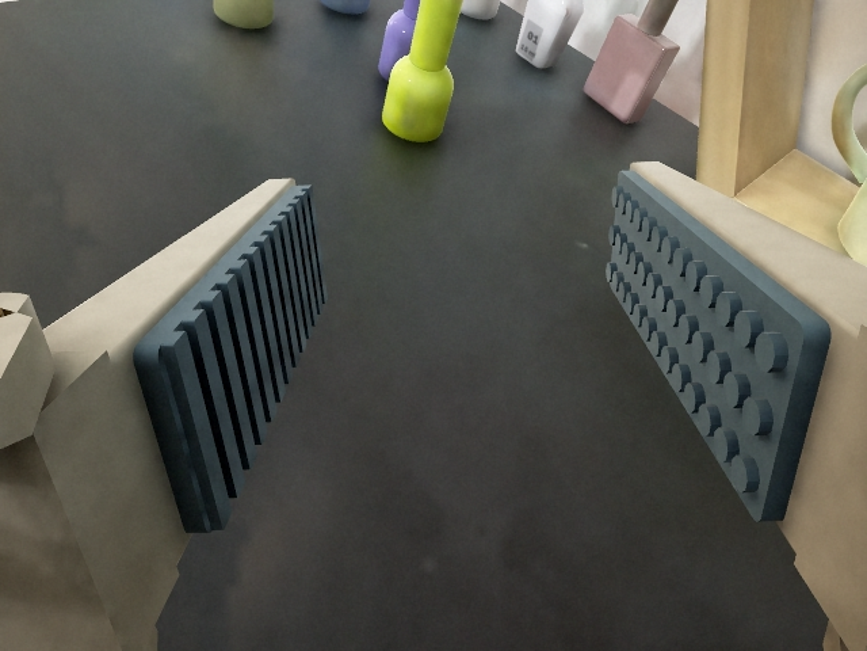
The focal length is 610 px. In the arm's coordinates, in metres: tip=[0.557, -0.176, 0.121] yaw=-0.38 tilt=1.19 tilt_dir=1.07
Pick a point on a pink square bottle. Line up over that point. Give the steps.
Pink square bottle: at (649, 57)
Spot straight below the gripper: (367, 494)
Gap right in the image: about 0.128 m
Gap up in the image: about 0.246 m
Image right, in the arm's axes = (cos(yaw), sin(yaw)) = (cos(-0.38), sin(-0.38)) = (0.929, -0.371)
Image up, in the arm's axes = (-sin(yaw), cos(yaw)) = (0.371, 0.929)
Move = gap right * image right + gap up * image up = 0.128 * (0.929, -0.371) + 0.246 * (0.371, 0.929) = (0.210, 0.181) m
Target = tip + move = (0.557, -0.176) + (0.210, 0.181) = (0.767, 0.005) m
Distance to move = sqrt(0.210^2 + 0.181^2) = 0.277 m
Lined up before moving (within 0.02 m)? 0.277 >= 0.02, so no
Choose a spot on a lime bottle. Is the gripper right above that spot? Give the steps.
Lime bottle: at (426, 99)
Spot straight below the gripper: (367, 494)
Gap right in the image: about 0.010 m
Gap up in the image: about 0.177 m
Image right, in the arm's axes = (cos(yaw), sin(yaw)) = (cos(-0.38), sin(-0.38)) = (0.929, -0.371)
Image up, in the arm's axes = (-sin(yaw), cos(yaw)) = (0.371, 0.929)
Move = gap right * image right + gap up * image up = 0.010 * (0.929, -0.371) + 0.177 * (0.371, 0.929) = (0.075, 0.161) m
Target = tip + move = (0.557, -0.176) + (0.075, 0.161) = (0.632, -0.015) m
Distance to move = sqrt(0.075^2 + 0.161^2) = 0.178 m
Lined up (within 0.02 m)? 0.178 >= 0.02, so no
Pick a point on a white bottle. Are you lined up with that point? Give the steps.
White bottle: at (554, 23)
Spot straight below the gripper: (367, 494)
Gap right in the image: about 0.083 m
Gap up in the image: about 0.284 m
Image right, in the arm's axes = (cos(yaw), sin(yaw)) = (cos(-0.38), sin(-0.38)) = (0.929, -0.371)
Image up, in the arm's axes = (-sin(yaw), cos(yaw)) = (0.371, 0.929)
Move = gap right * image right + gap up * image up = 0.083 * (0.929, -0.371) + 0.284 * (0.371, 0.929) = (0.182, 0.233) m
Target = tip + move = (0.557, -0.176) + (0.182, 0.233) = (0.739, 0.057) m
Distance to move = sqrt(0.182^2 + 0.233^2) = 0.296 m
Lined up (within 0.02 m)? 0.296 >= 0.02, so no
